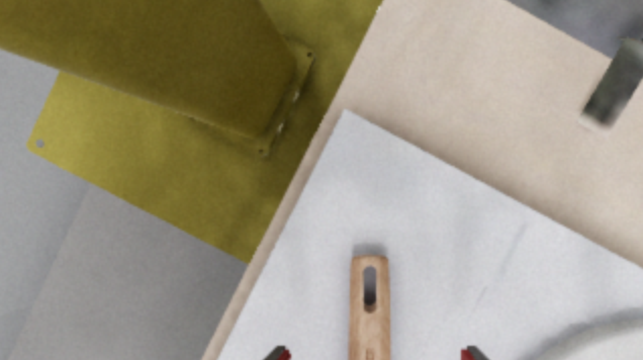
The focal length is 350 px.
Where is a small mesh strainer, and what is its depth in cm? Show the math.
Location: (360, 332)
Opposite edges: (347, 349), (390, 349)
Span in the image = 390 - 347 = 43 px
Physical span ~ 2.3 cm
Depth = focal length * physical span / span in the image = 350 * 2.3 / 43 = 18.7 cm
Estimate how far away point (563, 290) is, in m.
0.204
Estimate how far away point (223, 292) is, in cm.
84.3
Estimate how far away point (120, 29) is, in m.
0.220
